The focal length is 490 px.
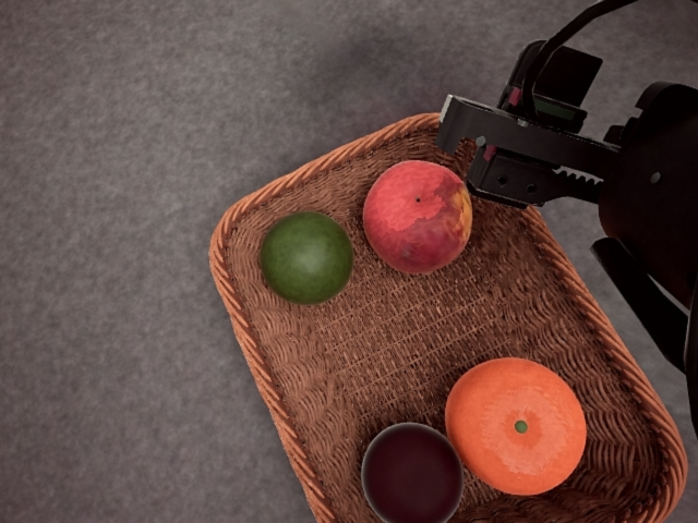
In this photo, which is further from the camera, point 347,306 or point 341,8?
point 341,8

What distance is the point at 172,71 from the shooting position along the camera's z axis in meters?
0.438

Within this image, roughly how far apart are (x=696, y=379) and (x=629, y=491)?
0.194 metres

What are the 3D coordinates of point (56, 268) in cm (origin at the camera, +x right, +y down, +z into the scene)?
(-24.2, 0.6, 39.9)

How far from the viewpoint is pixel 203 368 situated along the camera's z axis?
367mm

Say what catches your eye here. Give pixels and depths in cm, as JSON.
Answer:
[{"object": "green fruit", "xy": [311, 246], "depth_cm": 31.2}, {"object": "dark purple fruit", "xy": [398, 458], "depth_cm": 27.6}, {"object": "orange mandarin", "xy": [518, 438], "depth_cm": 27.0}]

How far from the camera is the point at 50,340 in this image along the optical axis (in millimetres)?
384

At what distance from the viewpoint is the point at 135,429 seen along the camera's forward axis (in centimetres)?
36.0

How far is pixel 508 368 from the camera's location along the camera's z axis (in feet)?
0.924

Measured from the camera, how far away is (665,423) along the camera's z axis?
270mm

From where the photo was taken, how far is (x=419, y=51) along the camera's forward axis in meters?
0.420

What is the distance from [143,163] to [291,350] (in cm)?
21.7

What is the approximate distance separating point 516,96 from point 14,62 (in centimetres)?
49.0

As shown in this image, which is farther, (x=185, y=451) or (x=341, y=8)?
(x=341, y=8)

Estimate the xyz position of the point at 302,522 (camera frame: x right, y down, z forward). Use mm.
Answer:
(-32, 179, 334)

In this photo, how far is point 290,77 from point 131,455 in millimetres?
329

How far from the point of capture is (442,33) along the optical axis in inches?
16.64

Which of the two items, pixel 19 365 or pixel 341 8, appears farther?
pixel 341 8
